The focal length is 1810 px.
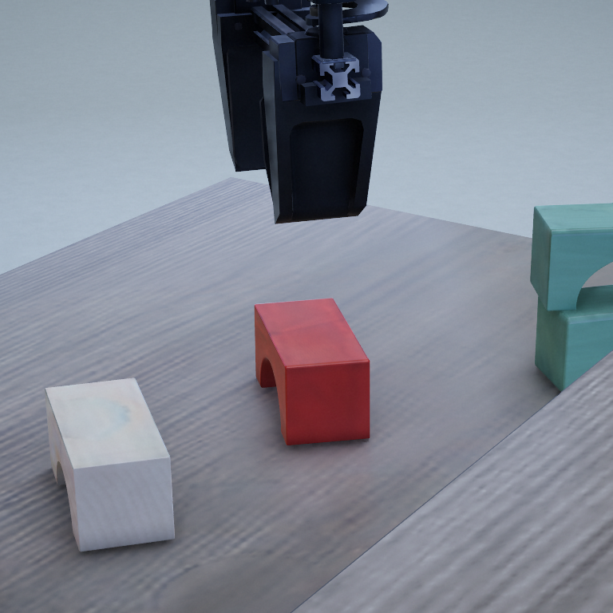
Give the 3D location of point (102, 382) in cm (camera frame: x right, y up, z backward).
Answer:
(-6.7, -2.5, -59.3)

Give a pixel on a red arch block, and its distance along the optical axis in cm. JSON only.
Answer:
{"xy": [319, 346], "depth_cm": 61.7}

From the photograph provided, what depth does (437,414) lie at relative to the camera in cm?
63.6

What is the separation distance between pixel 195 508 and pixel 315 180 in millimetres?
142

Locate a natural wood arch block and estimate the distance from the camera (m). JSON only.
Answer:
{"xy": [120, 475], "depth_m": 0.539}

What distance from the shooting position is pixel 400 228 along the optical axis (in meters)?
0.823

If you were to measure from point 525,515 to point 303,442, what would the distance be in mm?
332

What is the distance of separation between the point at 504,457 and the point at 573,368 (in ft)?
1.146

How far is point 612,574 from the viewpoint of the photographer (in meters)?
0.266

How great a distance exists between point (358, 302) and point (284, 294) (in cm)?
3.2

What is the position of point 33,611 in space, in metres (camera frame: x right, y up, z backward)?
(-0.078, -0.087, -0.515)

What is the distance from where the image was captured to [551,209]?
65.5 centimetres

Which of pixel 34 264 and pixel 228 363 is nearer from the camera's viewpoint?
pixel 228 363

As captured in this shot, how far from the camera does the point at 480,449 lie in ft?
2.001

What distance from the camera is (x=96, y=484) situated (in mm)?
538

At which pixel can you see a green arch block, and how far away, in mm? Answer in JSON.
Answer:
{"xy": [559, 255], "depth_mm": 637}

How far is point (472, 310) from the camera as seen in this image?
2.389 ft

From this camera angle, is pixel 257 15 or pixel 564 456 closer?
pixel 564 456

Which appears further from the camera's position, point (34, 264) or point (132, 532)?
point (34, 264)

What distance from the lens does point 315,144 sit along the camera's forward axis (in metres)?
0.471
